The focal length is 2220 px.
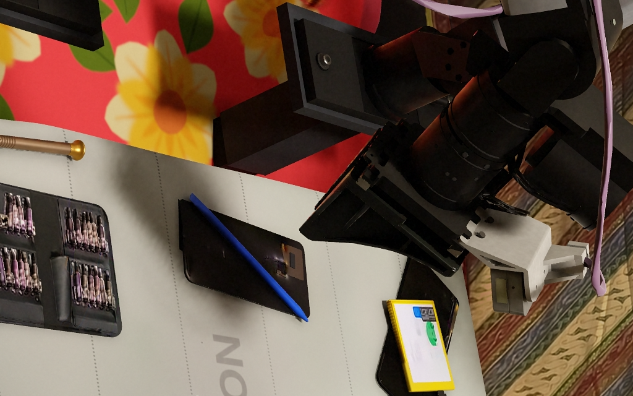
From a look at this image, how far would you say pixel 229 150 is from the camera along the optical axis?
6.608 ft

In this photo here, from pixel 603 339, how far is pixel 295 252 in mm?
449

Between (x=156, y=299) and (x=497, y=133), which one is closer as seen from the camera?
(x=497, y=133)

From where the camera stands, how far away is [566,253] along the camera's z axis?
1.55 m

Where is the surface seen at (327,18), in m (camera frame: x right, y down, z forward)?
(0.009, -0.154, 1.919)

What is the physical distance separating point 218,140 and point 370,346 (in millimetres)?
293

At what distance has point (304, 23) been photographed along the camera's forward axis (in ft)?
6.14

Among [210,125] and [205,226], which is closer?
[205,226]

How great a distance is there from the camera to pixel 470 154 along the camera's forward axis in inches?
58.85

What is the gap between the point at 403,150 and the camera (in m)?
1.55

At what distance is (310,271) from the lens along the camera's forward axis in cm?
180.7

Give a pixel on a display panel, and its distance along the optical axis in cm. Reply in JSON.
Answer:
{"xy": [214, 262], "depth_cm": 170.9}

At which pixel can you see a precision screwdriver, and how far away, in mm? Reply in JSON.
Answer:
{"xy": [51, 148], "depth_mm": 1597}

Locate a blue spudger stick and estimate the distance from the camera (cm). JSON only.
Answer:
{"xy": [253, 262], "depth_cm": 173.8}

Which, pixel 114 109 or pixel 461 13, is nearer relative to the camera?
pixel 461 13

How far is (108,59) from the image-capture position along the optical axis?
1.95 metres

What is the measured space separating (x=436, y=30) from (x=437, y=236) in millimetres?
409

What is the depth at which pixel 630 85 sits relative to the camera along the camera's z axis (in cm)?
216.4

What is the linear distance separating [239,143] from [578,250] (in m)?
0.52

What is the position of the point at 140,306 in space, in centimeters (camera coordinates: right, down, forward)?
(-12.9, 8.0, 163.1)
